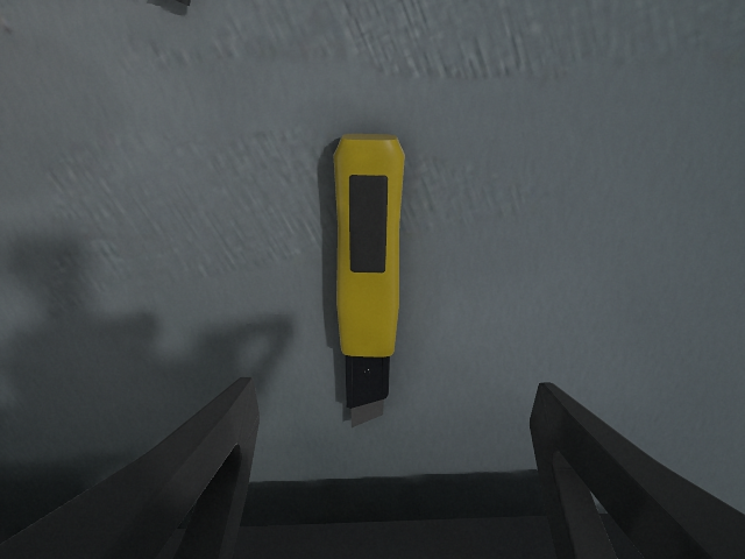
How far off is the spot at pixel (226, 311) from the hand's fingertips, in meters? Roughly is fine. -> Around 0.15 meters to the spot at pixel (226, 311).
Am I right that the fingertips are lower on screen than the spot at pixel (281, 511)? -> No.
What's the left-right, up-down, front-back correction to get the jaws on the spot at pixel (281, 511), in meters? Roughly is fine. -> About 0.07 meters to the left, 0.22 meters down and 0.11 meters forward.
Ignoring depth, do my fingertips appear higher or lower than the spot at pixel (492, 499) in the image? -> In the image, the fingertips appear higher than the spot at pixel (492, 499).
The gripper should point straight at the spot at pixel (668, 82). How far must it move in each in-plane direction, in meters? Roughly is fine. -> Adjust 0.11 meters to the right and 0.05 meters up.
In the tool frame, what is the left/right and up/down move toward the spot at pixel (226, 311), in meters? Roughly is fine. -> The in-plane displacement from the gripper axis to the spot at pixel (226, 311) amounts to 0.08 meters to the left and 0.06 meters down.
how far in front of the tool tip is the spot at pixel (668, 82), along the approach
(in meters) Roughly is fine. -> The spot at pixel (668, 82): 0.12 meters.
